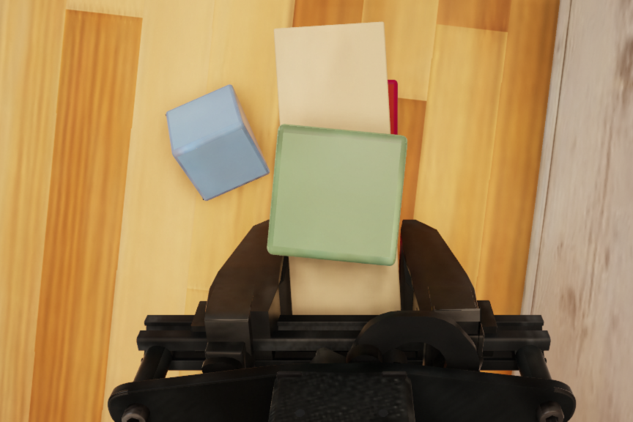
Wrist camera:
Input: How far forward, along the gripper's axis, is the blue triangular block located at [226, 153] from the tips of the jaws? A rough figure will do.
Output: Around 6 cm to go.
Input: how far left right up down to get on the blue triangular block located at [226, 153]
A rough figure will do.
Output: Adjust 5 cm left and 0 cm up.
